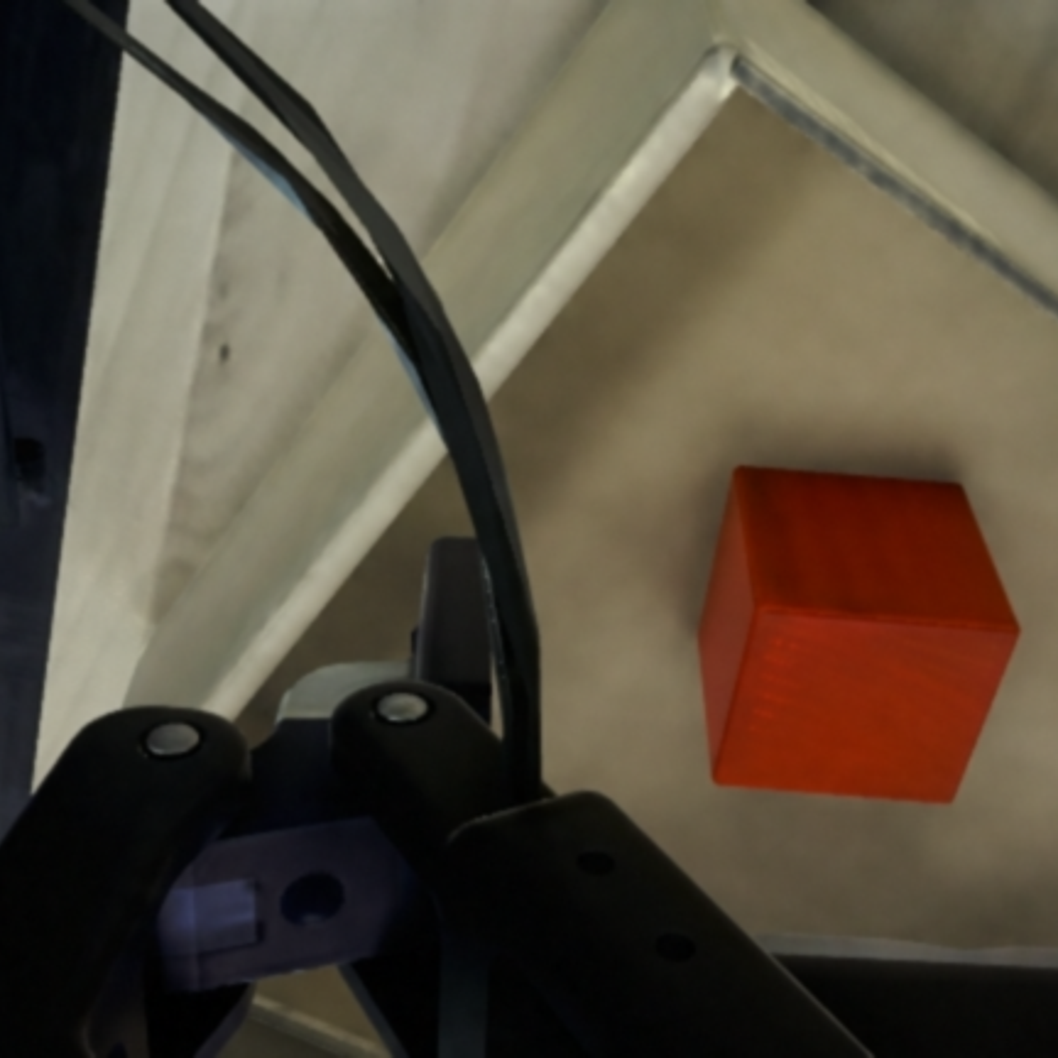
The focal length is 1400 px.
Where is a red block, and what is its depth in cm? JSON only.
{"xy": [848, 674], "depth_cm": 27.7}
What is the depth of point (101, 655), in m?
0.36
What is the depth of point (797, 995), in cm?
8.1
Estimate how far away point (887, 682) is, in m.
0.28
